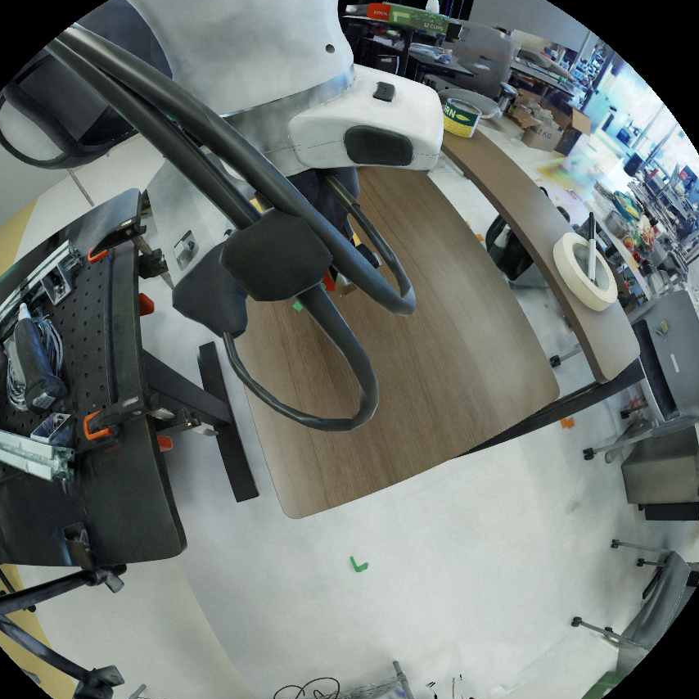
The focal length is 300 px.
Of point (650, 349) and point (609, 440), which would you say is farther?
point (609, 440)

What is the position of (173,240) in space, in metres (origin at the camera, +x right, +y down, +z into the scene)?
(-0.095, -0.062, 0.135)

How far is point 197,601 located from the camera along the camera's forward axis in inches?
28.07

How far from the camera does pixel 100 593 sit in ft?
2.022

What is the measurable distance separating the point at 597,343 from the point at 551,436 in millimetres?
1109

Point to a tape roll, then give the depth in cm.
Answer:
(567, 250), 29.8 cm

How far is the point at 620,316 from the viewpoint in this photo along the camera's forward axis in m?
0.309

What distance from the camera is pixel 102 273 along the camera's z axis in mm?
304

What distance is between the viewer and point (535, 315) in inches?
52.40

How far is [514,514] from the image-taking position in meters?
0.966

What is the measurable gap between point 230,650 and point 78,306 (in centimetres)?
128.2

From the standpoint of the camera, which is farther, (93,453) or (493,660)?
(493,660)

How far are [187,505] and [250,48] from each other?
1182 mm

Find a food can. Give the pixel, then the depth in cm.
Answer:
(459, 122), 39.3 cm

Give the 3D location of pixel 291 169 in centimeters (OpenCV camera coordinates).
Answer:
(-2.7, -9.1, 12.8)

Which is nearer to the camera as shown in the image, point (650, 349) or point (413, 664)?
point (413, 664)

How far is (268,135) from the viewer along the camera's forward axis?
4.13 inches

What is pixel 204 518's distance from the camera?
2.786ft

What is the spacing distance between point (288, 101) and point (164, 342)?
1.235m
